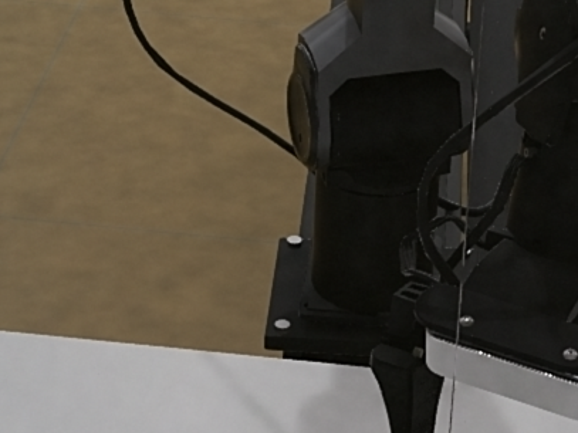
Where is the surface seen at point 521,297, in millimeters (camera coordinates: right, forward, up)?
(95, 919, -33)

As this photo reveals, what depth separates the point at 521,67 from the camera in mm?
941

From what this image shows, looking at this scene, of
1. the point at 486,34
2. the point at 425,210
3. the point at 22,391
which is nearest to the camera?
the point at 425,210

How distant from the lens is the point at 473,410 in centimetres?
120.8

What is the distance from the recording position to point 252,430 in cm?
118.8

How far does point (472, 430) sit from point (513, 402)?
0.04m

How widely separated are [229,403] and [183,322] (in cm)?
141.6

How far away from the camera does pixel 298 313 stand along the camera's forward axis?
4.336ft

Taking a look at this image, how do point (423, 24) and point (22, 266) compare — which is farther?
point (22, 266)

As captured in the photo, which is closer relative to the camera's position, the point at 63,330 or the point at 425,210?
the point at 425,210

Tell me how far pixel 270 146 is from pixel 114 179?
0.722ft

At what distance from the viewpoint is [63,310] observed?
2.64 meters

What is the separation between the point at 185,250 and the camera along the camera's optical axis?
2.76 m

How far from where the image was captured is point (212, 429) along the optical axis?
118.8 cm

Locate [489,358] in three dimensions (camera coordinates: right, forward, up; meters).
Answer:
(0.080, 0.901, -0.057)

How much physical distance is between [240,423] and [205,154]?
178.1cm

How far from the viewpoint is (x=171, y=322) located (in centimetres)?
262.1

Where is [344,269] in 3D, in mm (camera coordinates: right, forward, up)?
(32, 1306, -30)

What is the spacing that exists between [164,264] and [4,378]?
4.939 ft

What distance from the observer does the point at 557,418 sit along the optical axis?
47.43 inches

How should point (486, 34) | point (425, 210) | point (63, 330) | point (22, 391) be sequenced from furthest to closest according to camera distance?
1. point (63, 330)
2. point (486, 34)
3. point (22, 391)
4. point (425, 210)

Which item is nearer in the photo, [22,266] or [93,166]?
[22,266]

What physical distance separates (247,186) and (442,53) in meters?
1.65
